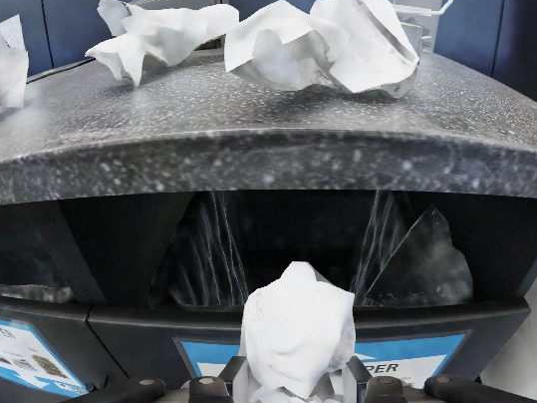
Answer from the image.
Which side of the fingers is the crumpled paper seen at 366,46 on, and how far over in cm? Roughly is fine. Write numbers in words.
Right by five centimetres.

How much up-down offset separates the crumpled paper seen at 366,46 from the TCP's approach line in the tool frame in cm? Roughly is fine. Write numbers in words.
Up by eighteen centimetres.

